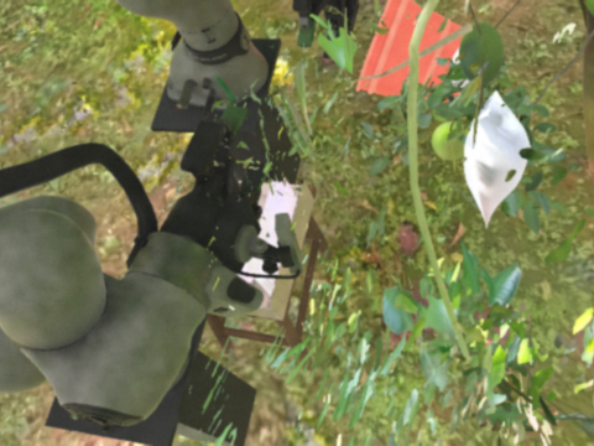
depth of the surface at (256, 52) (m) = 1.329
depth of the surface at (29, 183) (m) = 0.552
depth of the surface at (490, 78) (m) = 0.731
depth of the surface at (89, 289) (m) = 0.546
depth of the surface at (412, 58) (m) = 0.615
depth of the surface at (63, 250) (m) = 0.519
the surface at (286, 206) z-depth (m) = 1.217
